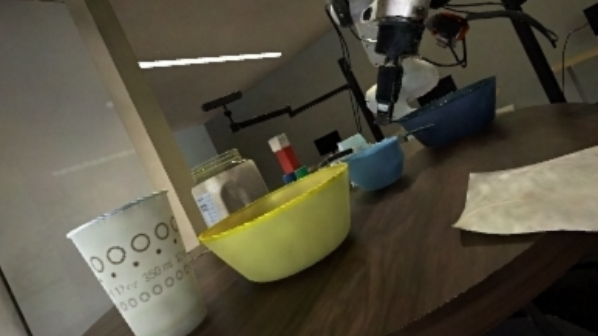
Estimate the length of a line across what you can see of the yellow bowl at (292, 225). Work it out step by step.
Actual size ≈ 13.0 cm
Edge pixels: (225, 262), (349, 200)
Size in the image = √((349 − 225)² + (262 − 200)²) = 139 px
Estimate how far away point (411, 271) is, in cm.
21.3
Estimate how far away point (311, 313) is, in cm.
22.2
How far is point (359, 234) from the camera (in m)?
0.329
